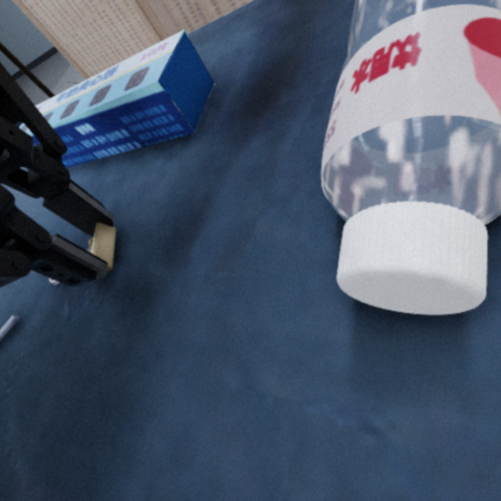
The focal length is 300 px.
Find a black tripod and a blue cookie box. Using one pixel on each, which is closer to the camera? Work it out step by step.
Black tripod: at (38, 84), depth: about 98.0 cm
Blue cookie box: at (129, 88), depth: about 20.0 cm
Depths: 20.0 < 98.0
Answer: blue cookie box
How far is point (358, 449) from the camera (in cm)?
9.0
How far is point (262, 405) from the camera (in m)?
0.11
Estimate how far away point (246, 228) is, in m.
0.15
